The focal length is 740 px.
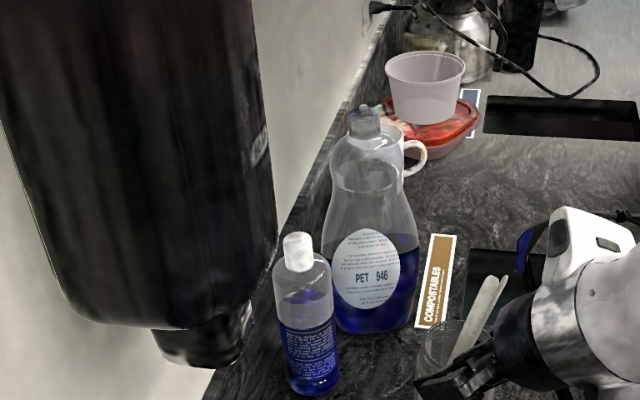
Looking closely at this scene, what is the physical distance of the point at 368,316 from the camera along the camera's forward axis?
81.9 centimetres

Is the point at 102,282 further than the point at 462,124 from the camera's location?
No

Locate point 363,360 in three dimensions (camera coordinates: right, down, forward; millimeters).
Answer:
(47, 174, 804)

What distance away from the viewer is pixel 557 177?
1075mm

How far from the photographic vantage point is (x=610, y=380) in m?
0.490

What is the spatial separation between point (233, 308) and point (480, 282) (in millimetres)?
784

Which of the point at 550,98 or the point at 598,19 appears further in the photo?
the point at 598,19

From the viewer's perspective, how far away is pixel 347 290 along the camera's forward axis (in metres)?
0.799

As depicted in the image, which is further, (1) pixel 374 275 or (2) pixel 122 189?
(1) pixel 374 275

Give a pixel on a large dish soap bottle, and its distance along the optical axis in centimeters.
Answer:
(382,222), 75.1 centimeters

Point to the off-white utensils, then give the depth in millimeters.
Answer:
(477, 307), 684 millimeters

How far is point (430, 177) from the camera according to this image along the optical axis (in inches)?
43.29

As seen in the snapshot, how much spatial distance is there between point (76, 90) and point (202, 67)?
53mm

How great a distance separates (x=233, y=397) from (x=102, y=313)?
328mm

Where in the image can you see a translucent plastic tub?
(410,77)

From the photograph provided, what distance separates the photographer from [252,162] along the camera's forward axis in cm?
36.4

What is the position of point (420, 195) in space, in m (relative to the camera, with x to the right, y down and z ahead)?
(0.144, -0.007, 1.063)

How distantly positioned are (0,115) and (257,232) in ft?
0.437

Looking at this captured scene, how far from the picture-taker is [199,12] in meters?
0.304

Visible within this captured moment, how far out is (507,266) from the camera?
95.7cm
